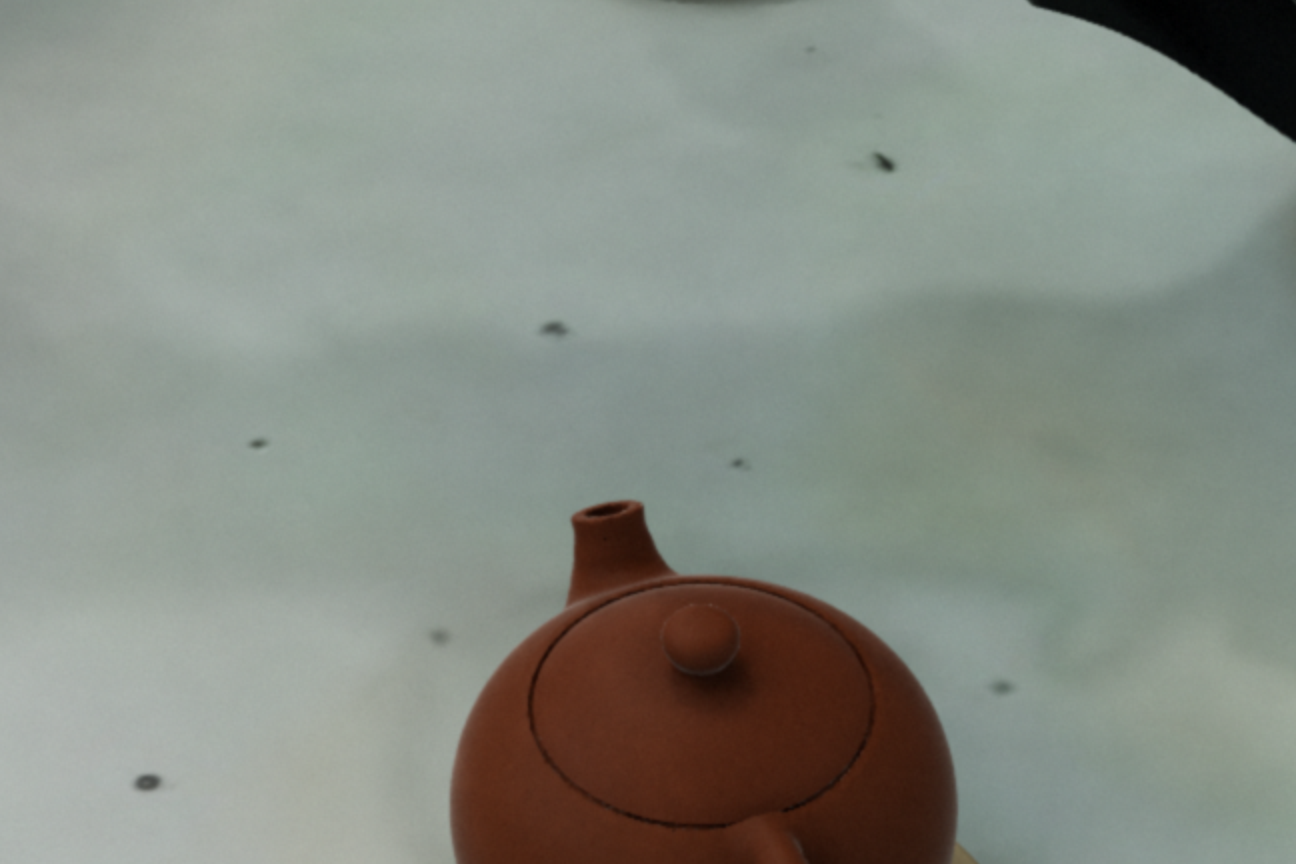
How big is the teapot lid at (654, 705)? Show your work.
Real size: about 5.7 cm
Opposite edges: (534, 705), (870, 705)
Apparent size = 870 - 534 = 336 px
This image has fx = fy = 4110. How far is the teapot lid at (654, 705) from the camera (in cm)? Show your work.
Distance = focal length * real size / apparent size = 4110 * 5.7 / 336 = 69.7 cm
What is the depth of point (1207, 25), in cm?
78.9
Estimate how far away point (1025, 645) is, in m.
0.799
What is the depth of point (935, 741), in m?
0.703
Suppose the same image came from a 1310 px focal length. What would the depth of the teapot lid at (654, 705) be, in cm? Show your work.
Distance = focal length * real size / apparent size = 1310 * 5.7 / 336 = 22.2 cm
